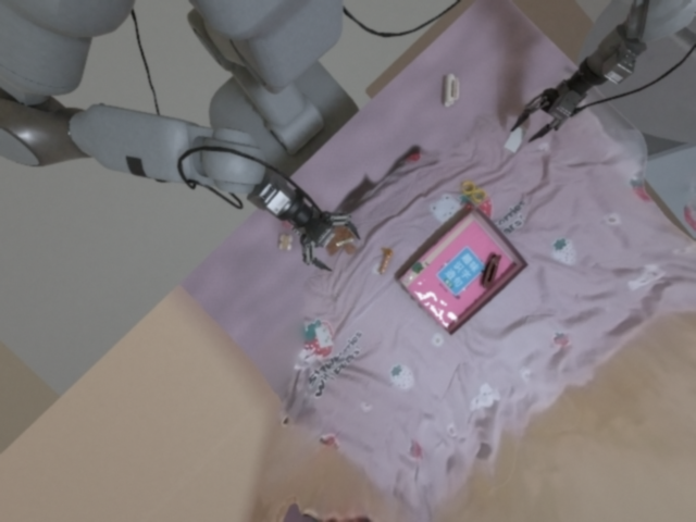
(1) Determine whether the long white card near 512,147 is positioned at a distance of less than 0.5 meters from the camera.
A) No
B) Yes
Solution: A) No
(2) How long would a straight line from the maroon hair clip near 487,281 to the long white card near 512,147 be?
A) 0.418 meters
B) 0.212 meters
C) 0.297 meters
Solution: A) 0.418 meters
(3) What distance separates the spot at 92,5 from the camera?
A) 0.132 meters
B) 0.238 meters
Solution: B) 0.238 meters
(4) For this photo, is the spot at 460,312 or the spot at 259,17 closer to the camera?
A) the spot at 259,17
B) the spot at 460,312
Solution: A) the spot at 259,17
